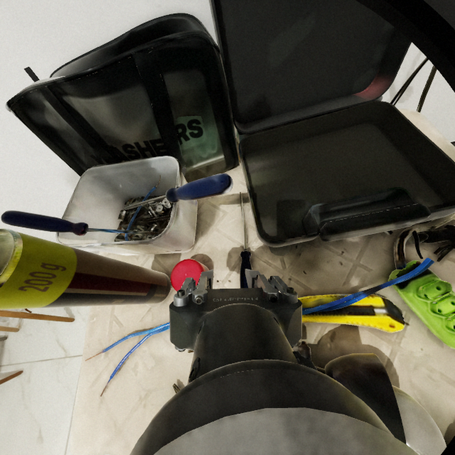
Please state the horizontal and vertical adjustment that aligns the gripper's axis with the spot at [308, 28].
Right 5.2 inches, up 15.1 inches.
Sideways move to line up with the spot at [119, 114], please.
Left 6.0 inches.
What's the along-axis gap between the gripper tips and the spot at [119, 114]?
0.4 inches.
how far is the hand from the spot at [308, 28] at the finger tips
16.1 inches.
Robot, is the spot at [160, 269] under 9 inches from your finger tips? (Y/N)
Y.
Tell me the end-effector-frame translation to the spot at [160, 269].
Left 5.0 inches, down 0.9 inches, forward 3.3 inches.
